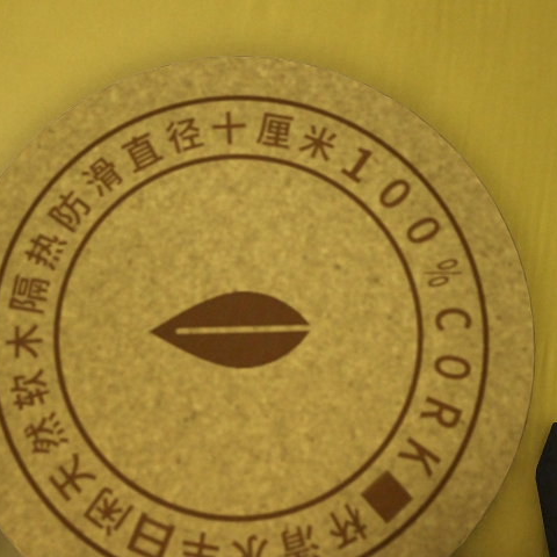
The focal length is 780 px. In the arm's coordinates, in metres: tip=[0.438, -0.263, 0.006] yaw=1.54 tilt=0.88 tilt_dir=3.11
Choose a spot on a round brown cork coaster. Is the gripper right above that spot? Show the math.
Round brown cork coaster: at (136, 266)
Spot straight below the gripper: (241, 445)
Gap right in the picture ≈ -0.018 m
Gap up in the picture ≈ 0.030 m
Picture right, in the arm's axes = (cos(yaw), sin(yaw)) = (cos(1.54), sin(1.54)) = (0.031, 1.000)
Picture up, in the arm's axes = (-sin(yaw), cos(yaw)) = (-1.000, 0.031)
Move = gap right × picture right + gap up × picture up = -0.018 × (0.031, 1.000) + 0.030 × (-1.000, 0.031) = (-0.031, -0.017) m
Target = tip + move = (0.438, -0.263) + (-0.031, -0.017) = (0.407, -0.280) m
Length of the move = √((-0.031)² + (-0.017)²) = 0.035 m
Lined up (within 0.02 m)? 0.035 ≥ 0.02, so no
